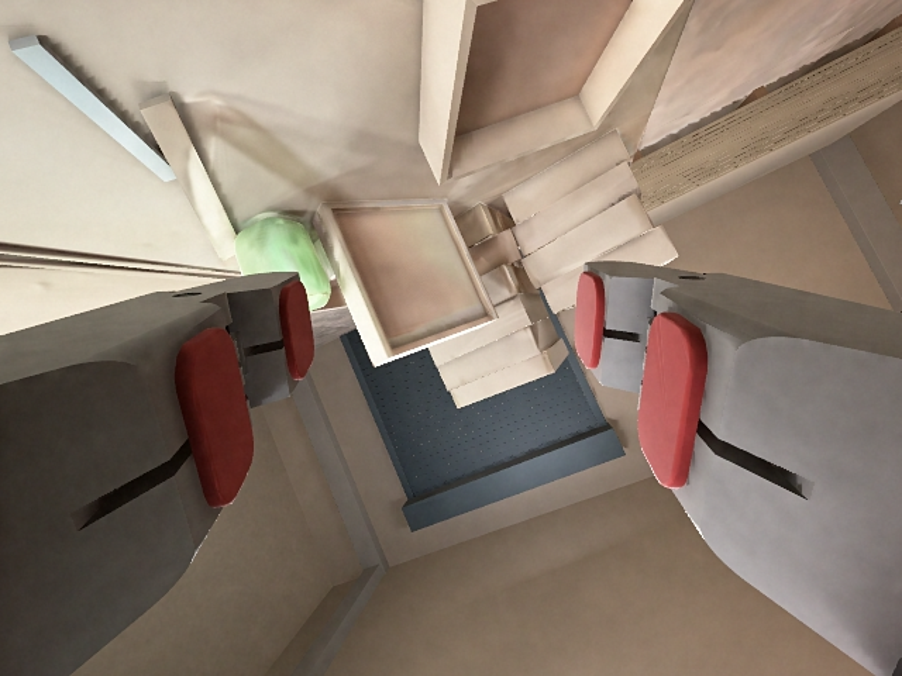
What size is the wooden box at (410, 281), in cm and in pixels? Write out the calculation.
Actual size ≈ 20.4 cm
Edges: (376, 201), (436, 343)
Apparent size = √((436 − 376)² + (343 − 201)²) = 154 px
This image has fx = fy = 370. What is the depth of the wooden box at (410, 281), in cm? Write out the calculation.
Distance from the camera = focal length × actual size ÷ apparent size = 370 × 20.4 ÷ 154 = 49.0 cm
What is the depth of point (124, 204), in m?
0.32
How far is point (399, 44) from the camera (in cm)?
28.5
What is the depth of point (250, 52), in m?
0.24
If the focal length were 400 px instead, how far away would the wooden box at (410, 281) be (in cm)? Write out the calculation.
Distance from the camera = focal length × actual size ÷ apparent size = 400 × 20.4 ÷ 154 = 53.0 cm
